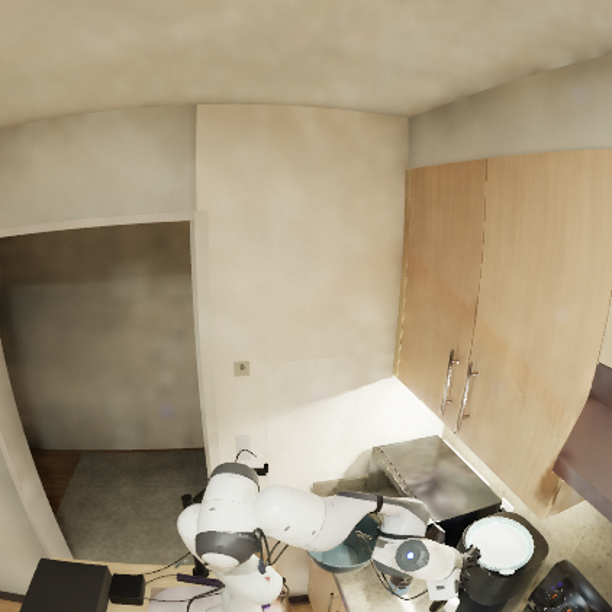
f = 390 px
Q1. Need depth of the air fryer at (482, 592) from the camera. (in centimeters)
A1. 84.4

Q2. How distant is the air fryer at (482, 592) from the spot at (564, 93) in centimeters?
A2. 127.5

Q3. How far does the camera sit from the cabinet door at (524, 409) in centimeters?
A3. 77.8

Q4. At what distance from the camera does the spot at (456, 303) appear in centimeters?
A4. 106.1

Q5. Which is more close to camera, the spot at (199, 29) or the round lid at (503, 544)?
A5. spot at (199, 29)

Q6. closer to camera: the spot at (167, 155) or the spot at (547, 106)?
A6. spot at (547, 106)

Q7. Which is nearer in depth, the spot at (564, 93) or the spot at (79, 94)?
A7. spot at (564, 93)

